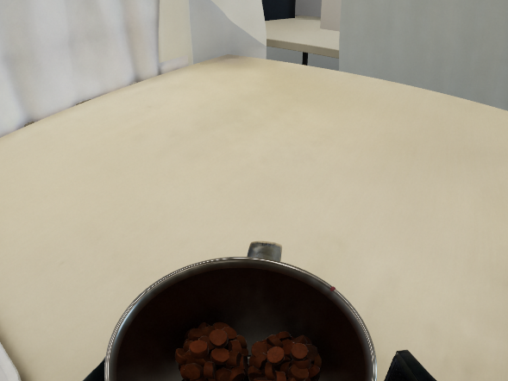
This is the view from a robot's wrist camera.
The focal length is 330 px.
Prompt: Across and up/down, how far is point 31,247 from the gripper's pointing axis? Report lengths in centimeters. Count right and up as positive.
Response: (-18.2, -2.2)

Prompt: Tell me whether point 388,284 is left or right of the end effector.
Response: right

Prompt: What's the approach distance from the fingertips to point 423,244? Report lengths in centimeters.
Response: 12.9

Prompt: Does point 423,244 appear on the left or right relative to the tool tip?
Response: right

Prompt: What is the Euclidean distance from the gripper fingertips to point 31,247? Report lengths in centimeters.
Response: 21.5

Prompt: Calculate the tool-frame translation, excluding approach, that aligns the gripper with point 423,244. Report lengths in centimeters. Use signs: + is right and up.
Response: (12.9, -2.2)

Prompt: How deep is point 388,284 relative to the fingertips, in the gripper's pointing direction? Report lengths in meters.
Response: 0.094

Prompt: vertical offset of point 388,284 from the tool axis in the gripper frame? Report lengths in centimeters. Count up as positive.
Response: -3.0

